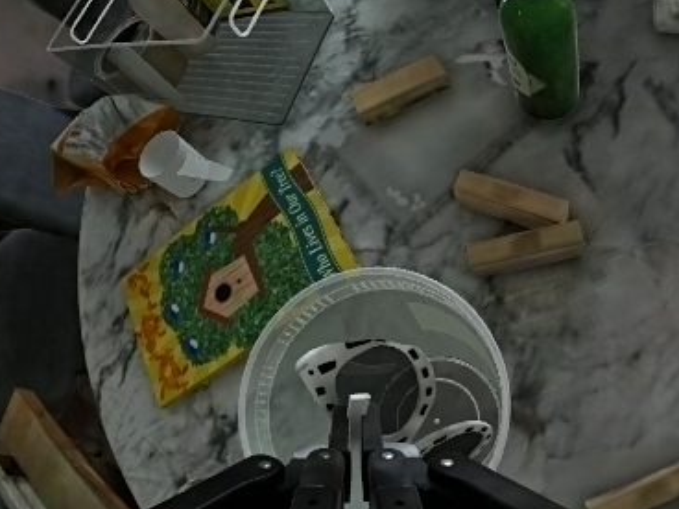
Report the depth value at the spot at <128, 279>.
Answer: 17.9 inches
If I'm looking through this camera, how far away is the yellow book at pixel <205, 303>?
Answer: 16.1 inches
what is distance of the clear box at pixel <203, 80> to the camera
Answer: 16.1 inches
